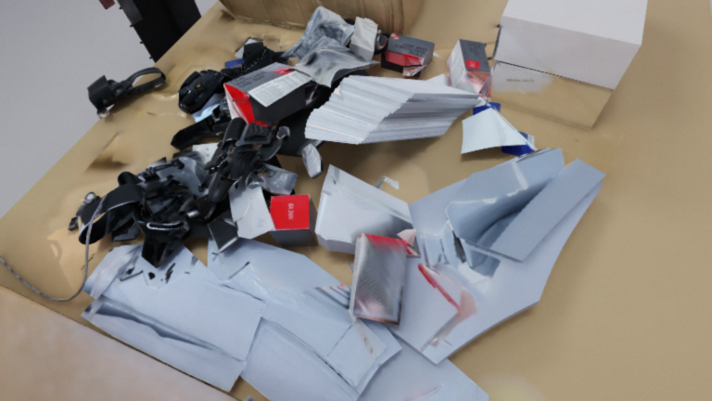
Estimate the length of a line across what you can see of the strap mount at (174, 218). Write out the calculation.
True span ~ 9.6 cm
Edge pixels: (135, 221), (209, 217)
Span in pixels = sqrt((209 - 135)**2 + (221 - 217)**2) = 74 px
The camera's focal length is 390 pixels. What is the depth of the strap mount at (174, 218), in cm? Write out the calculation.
Distance = focal length * true span / span in pixels = 390 * 9.6 / 74 = 50.6 cm
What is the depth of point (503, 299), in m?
0.463
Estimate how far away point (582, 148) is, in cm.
63.6
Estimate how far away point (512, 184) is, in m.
0.554
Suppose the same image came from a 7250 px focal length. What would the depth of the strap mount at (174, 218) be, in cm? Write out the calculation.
Distance = focal length * true span / span in pixels = 7250 * 9.6 / 74 = 940.5 cm
